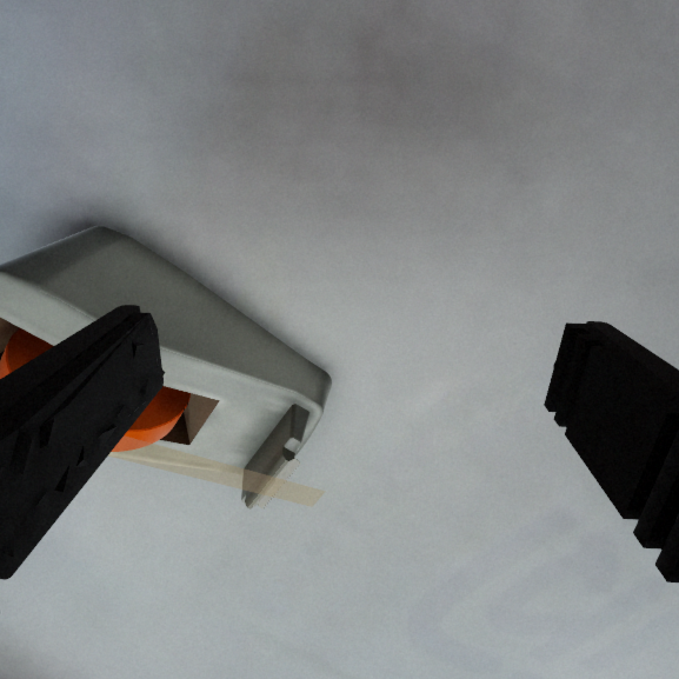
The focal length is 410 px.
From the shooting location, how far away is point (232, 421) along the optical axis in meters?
0.153

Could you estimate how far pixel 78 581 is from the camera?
9.25 inches

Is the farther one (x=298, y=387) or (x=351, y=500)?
(x=351, y=500)

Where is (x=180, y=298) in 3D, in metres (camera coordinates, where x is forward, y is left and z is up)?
(0.148, 0.058, 0.015)

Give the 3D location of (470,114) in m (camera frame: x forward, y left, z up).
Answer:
(0.139, -0.045, 0.078)

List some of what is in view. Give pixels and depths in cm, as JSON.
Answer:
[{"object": "orange disc", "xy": [166, 408], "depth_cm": 13.7}]

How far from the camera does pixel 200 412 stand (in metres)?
0.154

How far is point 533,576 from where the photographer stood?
0.767 ft

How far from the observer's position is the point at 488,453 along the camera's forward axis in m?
0.199

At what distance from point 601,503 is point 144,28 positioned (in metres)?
0.281

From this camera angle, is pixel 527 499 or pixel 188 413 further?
pixel 527 499

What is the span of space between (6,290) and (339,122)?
0.114 metres

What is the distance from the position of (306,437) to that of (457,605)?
0.161 m

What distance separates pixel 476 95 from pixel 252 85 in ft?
0.250

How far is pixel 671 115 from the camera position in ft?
0.458

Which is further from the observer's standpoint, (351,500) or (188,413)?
(351,500)

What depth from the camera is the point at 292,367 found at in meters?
0.166

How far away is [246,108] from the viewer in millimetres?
138
